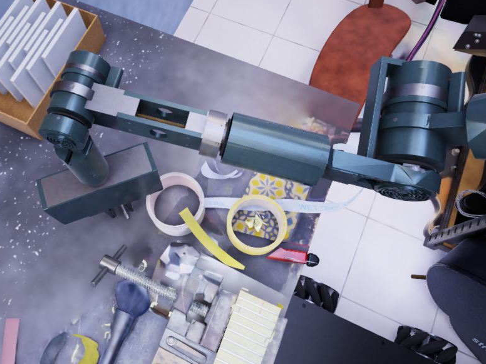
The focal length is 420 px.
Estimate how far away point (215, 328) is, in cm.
55.2
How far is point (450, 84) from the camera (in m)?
0.408
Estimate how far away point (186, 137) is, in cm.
40.8
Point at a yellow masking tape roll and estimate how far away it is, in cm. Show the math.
Pixel: (267, 201)
Endpoints: (234, 245), (277, 202)
Size in the image = √((277 − 234)² + (245 − 202)²) = 61 px
True size ≈ 9.2 cm
Depth = focal length × true size / size in the image = 420 × 9.2 / 61 = 63.3 cm
